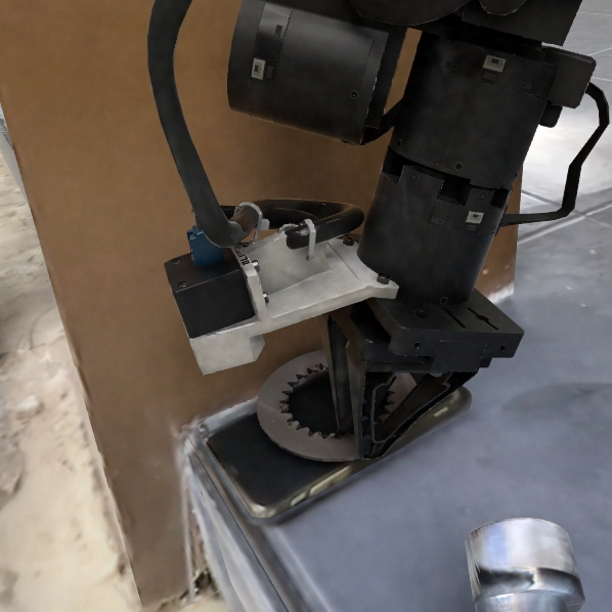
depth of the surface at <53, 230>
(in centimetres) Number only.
30.6
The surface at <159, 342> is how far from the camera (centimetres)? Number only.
36.1
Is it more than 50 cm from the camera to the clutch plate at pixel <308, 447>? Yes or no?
No.
